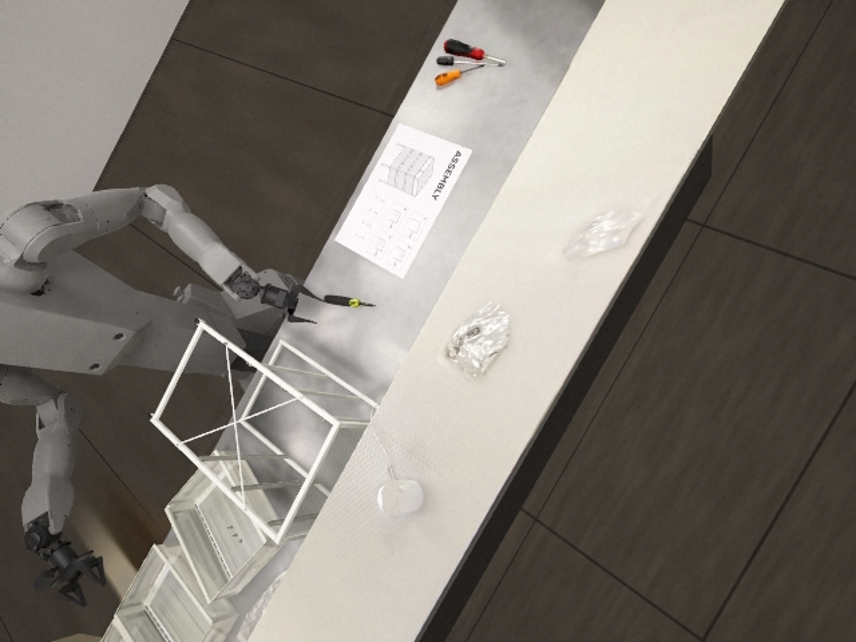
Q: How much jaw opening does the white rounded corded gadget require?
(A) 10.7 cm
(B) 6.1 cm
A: (B) 6.1 cm
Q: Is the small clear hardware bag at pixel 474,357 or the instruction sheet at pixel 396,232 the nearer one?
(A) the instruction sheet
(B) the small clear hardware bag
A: (B) the small clear hardware bag
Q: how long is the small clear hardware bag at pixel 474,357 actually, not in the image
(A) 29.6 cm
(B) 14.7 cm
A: (B) 14.7 cm
